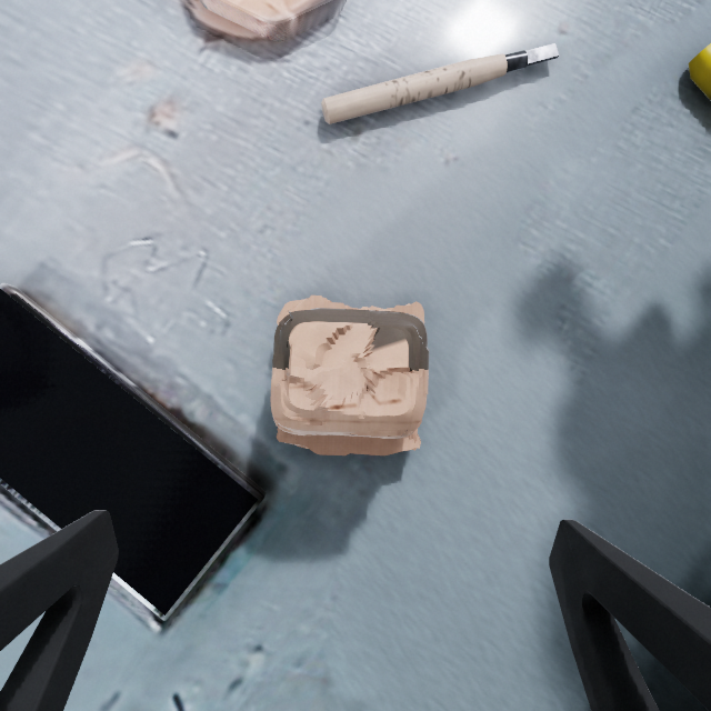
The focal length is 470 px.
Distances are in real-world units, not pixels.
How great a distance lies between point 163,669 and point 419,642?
4.90 inches

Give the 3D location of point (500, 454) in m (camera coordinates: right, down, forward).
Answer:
(0.074, 0.051, 0.241)

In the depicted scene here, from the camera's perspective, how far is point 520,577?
0.236 m

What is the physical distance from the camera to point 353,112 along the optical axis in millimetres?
243

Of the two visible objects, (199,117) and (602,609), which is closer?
(602,609)

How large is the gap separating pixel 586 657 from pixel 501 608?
0.157m

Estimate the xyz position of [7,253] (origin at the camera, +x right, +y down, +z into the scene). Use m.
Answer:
(-0.178, -0.052, 0.243)

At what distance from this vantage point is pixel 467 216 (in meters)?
0.250

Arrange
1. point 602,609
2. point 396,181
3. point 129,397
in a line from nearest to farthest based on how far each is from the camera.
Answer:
point 602,609
point 129,397
point 396,181

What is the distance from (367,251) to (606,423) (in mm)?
152

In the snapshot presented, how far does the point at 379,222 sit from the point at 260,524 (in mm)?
165

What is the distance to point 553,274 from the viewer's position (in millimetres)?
249

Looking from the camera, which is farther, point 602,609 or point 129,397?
point 129,397

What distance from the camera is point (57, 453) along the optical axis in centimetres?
22.5

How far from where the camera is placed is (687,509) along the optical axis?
0.241 metres

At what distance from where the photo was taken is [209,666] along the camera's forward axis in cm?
23.0

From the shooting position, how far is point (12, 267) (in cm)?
24.2
